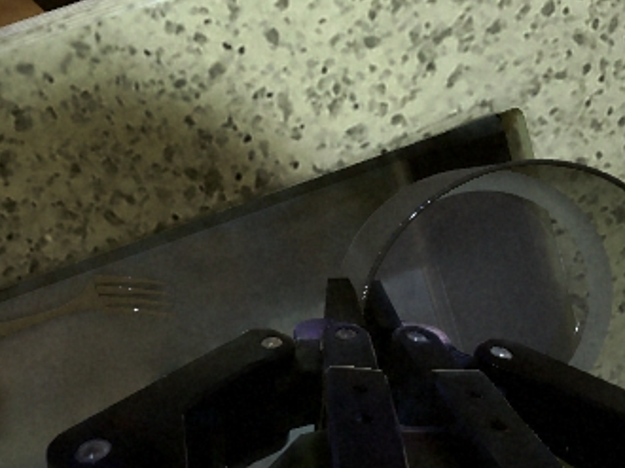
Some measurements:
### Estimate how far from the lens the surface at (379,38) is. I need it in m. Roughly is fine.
It's 0.21m away.

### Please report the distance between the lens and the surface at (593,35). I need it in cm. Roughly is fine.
Looks like 22cm.

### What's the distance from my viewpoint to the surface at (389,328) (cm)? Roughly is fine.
It's roughly 14cm from the lens.

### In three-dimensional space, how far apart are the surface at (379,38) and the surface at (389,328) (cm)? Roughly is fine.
Looks like 12cm.

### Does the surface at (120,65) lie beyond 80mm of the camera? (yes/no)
Yes

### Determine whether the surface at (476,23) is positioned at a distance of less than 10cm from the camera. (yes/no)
No

